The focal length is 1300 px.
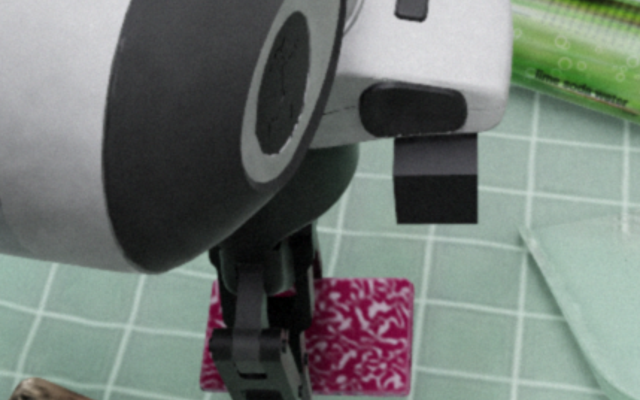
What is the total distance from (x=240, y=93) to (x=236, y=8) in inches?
0.68

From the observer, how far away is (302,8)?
0.291 metres

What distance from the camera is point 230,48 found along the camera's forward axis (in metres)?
0.263

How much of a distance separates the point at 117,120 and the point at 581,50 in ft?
1.577

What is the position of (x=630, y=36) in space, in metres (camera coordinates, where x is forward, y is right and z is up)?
(0.693, 0.157, 0.083)

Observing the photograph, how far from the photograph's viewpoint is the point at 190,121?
262 millimetres

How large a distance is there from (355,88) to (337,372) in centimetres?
19.4

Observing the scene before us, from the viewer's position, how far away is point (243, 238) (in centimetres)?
44.2

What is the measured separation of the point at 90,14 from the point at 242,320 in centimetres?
21.4

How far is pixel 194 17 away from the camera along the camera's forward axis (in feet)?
0.848

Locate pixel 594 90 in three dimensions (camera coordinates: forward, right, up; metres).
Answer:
(0.705, 0.142, 0.057)

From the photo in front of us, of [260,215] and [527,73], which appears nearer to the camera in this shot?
[260,215]

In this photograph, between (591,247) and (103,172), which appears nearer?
(103,172)

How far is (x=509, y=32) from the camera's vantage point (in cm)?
40.3

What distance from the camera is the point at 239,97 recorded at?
267mm

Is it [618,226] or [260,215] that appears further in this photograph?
[618,226]

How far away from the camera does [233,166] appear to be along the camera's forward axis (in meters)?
0.275
